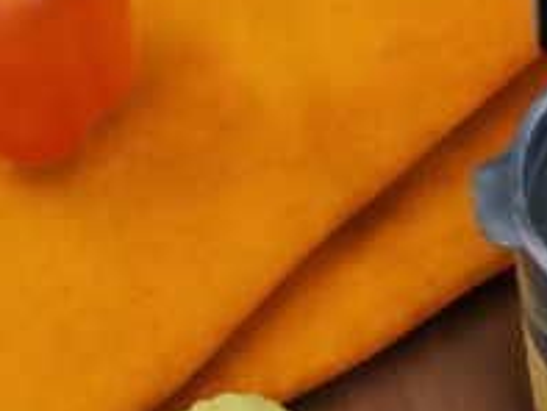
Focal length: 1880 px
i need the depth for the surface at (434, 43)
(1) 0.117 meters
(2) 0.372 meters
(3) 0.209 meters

2

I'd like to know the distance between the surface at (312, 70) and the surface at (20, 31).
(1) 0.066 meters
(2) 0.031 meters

1

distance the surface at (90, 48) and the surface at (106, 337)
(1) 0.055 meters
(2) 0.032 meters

1

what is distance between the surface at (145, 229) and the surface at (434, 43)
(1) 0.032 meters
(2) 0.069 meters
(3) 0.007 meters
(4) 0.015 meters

2

